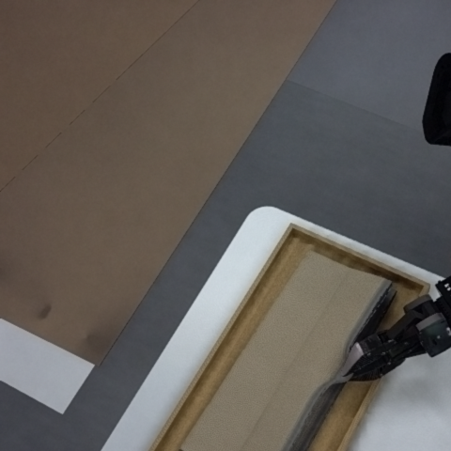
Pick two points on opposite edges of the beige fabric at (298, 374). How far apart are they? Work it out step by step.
Real size ≈ 16.8 cm
Edges: (248, 342), (336, 398)
Size in pixels = sqrt((336 - 248)^2 + (398 - 342)^2) = 104 px
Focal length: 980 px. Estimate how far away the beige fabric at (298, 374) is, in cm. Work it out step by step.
Depth = focal length * real size / size in pixels = 980 * 16.8 / 104 = 158.3 cm
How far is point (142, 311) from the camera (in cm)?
248.5
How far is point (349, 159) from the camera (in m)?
2.690
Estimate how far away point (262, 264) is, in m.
1.651
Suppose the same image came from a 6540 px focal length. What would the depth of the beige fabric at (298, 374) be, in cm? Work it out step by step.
Depth = focal length * real size / size in pixels = 6540 * 16.8 / 104 = 1056.5 cm
